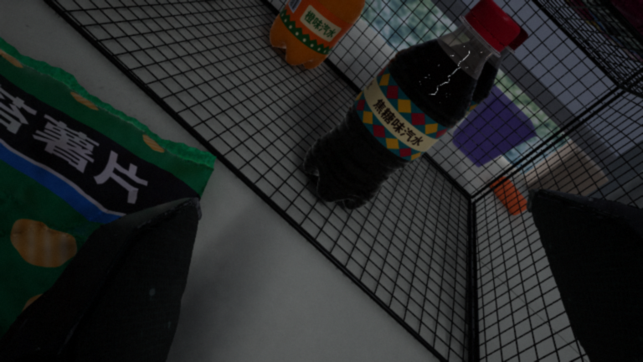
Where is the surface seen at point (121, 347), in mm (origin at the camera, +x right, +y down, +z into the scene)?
(-31, 26, 67)

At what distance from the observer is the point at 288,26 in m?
0.39

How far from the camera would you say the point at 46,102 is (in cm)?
17.4

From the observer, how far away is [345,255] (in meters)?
0.28

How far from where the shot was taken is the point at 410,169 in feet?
1.46

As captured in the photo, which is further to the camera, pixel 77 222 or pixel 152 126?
pixel 152 126

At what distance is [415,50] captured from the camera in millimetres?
250

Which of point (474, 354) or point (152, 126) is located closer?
point (152, 126)

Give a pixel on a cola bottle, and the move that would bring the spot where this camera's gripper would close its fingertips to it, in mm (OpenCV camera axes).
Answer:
[424, 71], offset (47, -66, 137)

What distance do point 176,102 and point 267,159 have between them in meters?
0.07

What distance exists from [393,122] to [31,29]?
203 millimetres

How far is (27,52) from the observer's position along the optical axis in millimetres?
218

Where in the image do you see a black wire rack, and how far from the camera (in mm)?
(606, 3), 239 mm

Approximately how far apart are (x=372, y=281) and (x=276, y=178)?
91 mm

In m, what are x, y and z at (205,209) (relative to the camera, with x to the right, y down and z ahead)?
(-0.061, 0.015, 0.227)

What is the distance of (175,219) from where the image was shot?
3.53 inches

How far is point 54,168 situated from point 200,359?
91mm

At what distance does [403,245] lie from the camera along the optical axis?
33.5 centimetres

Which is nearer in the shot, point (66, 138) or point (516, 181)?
point (66, 138)
